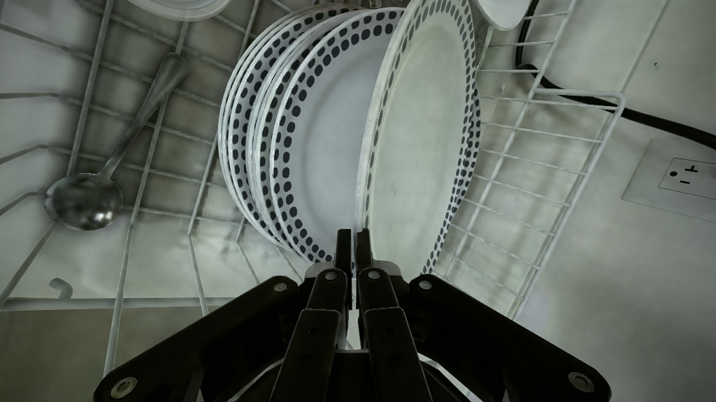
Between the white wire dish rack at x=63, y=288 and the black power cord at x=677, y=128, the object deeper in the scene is the black power cord.
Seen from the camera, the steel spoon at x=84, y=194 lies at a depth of 0.234 metres.
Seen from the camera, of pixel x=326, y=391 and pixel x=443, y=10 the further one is pixel x=443, y=10.
